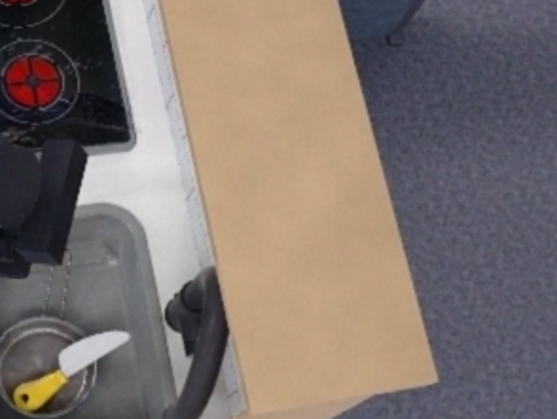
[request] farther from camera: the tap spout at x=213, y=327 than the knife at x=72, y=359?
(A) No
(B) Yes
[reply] A
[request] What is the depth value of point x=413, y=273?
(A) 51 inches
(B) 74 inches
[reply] B
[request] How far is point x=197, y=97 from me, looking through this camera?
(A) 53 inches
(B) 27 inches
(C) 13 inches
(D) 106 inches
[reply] B
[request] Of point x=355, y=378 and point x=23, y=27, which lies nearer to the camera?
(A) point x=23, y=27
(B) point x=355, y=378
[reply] B
